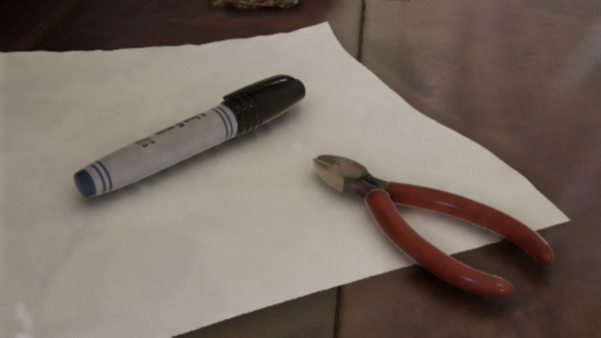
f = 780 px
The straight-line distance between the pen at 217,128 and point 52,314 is 131mm.
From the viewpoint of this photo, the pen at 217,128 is 384mm away.
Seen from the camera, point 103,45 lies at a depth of 526mm.
